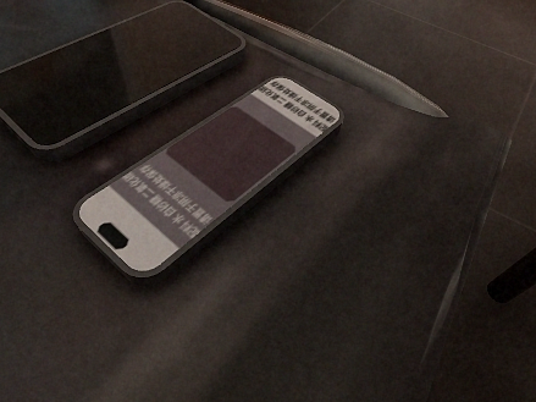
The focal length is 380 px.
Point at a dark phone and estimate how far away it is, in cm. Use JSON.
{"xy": [53, 120], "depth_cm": 20.6}
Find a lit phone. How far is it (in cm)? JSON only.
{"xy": [169, 204], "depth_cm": 18.3}
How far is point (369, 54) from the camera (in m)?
1.048
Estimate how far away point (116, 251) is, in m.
0.167
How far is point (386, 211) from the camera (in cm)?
20.4
